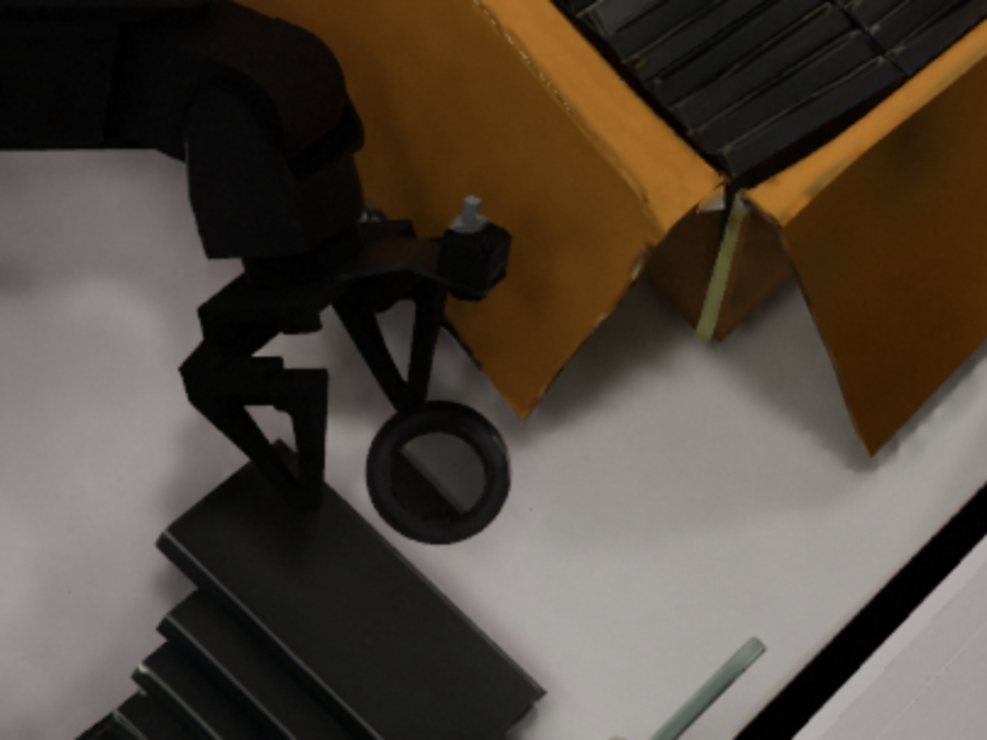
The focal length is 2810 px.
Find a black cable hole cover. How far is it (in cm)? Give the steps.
Location: (392, 433)
Edges: (366, 472), (510, 472)
Apparent size = 510 − 366 = 144 px
Actual size ≈ 7.3 cm
Distance = focal length × actual size ÷ apparent size = 2810 × 7.3 ÷ 144 = 142.5 cm
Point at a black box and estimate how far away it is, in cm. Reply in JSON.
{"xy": [277, 560], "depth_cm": 136.3}
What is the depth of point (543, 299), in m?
1.34
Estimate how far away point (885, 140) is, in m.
1.28
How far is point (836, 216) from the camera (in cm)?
128.5
